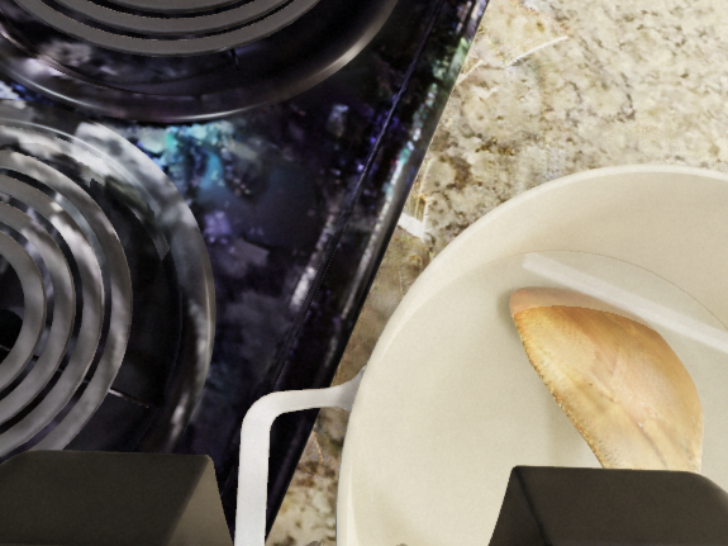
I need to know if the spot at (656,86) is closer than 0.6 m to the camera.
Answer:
Yes
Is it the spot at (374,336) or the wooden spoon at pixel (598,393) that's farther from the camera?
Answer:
The spot at (374,336) is the more distant one.
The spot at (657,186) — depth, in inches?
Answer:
The spot at (657,186) sits about 8.5 in away.
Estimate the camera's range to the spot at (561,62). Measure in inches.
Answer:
The spot at (561,62) sits about 13.7 in away.
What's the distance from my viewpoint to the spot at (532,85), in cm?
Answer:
Its depth is about 34.2 cm.
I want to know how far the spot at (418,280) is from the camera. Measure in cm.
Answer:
Maybe 18.5 cm.
